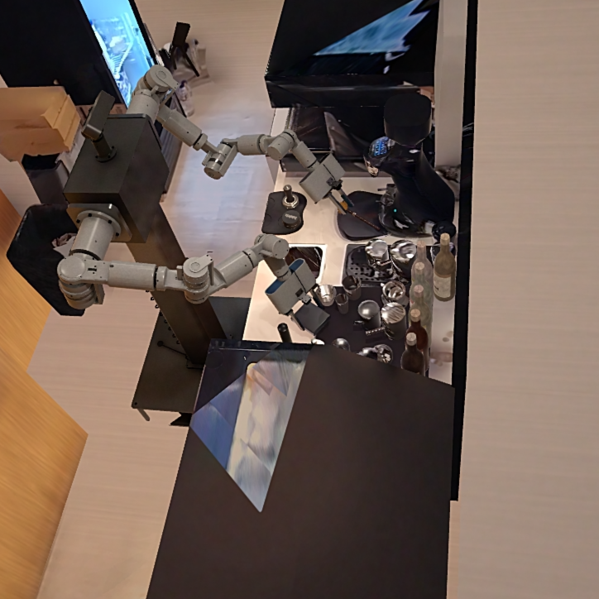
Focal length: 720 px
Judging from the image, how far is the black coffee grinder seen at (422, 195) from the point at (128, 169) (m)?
0.93

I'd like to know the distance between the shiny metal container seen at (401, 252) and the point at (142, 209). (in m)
0.84

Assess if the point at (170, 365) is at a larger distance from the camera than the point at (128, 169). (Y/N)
Y

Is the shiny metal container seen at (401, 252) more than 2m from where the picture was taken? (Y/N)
Y

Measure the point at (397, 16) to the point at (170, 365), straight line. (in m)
1.66

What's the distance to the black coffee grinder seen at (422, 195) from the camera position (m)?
2.34

